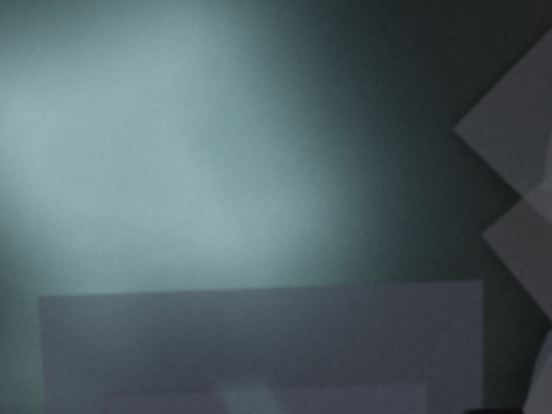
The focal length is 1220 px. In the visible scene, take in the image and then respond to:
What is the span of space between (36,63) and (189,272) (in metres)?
0.041

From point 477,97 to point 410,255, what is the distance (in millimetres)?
28

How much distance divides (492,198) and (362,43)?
33 millimetres

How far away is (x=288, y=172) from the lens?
195 mm

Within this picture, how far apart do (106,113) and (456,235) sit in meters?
0.060

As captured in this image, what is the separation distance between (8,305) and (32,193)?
19 millimetres

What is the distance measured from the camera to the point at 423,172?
7.70 inches

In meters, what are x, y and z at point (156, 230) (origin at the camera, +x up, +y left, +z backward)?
(-0.004, 0.019, -0.195)

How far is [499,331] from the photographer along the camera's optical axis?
0.202 m

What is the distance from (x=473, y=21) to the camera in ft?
0.627

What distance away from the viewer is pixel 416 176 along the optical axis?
0.196 meters

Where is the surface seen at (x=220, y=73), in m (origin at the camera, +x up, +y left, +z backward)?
(0.021, 0.009, -0.191)

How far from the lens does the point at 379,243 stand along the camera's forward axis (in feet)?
0.648

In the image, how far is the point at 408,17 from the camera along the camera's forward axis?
0.191 meters

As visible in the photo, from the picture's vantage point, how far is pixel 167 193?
7.64 inches

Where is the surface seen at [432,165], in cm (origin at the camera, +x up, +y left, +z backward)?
(0.7, -2.5, -19.6)

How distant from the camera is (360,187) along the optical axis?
0.642 ft
